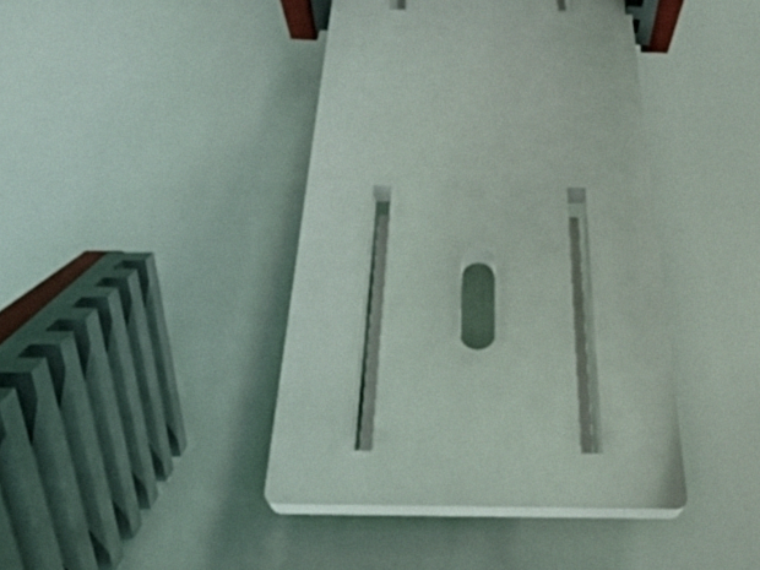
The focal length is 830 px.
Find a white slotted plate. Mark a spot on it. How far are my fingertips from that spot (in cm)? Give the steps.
Where the fingertips would meet: at (481, 350), depth: about 7.8 cm
White slotted plate: at (466, 102), depth: about 10.5 cm
Ahead = object depth - fingertip depth = 10.5 - 7.8 = 2.7 cm
Right of the fingertips: about -0.2 cm
Down from the fingertips: about -3.0 cm
Total distance = sqrt(ahead^2 + right^2 + down^2) = sqrt(2.7^2 + (-0.2)^2 + (-3.0)^2) = 4.0 cm
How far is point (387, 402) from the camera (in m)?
0.085
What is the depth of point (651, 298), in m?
0.091
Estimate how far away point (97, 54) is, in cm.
15.9
